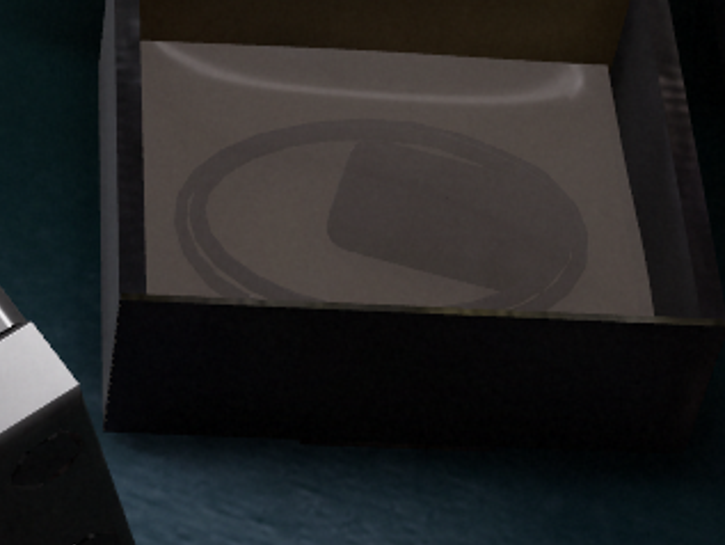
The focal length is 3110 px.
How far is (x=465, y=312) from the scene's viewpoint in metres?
0.518

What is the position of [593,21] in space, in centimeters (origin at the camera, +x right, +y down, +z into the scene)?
(4.4, -4.7, 59.1)

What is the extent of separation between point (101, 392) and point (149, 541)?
3.3cm

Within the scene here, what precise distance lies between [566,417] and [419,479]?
28 millimetres

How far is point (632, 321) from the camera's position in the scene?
0.522 meters

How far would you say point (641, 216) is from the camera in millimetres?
571

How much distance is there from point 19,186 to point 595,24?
0.114m

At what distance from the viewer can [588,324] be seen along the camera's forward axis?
522 millimetres

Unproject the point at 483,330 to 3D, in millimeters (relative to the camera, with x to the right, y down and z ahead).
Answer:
(20, 10, 521)

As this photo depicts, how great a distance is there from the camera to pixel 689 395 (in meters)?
0.538

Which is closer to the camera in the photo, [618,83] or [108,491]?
[108,491]

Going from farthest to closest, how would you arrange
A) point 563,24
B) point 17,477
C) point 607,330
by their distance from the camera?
point 563,24
point 607,330
point 17,477

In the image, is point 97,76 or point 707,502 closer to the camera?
point 707,502

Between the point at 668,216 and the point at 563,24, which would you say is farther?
the point at 563,24

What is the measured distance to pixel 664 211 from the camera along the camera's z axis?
0.554 meters

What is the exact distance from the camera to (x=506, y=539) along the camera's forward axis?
532 millimetres

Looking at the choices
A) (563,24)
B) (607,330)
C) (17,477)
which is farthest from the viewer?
(563,24)

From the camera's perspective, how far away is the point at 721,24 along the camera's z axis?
61.9cm

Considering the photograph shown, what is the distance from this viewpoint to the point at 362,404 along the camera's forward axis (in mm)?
534

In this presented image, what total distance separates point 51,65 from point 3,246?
0.048 m

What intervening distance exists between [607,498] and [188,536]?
7.4 cm

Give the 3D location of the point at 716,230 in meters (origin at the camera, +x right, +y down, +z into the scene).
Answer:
(0.067, -0.008, 0.588)
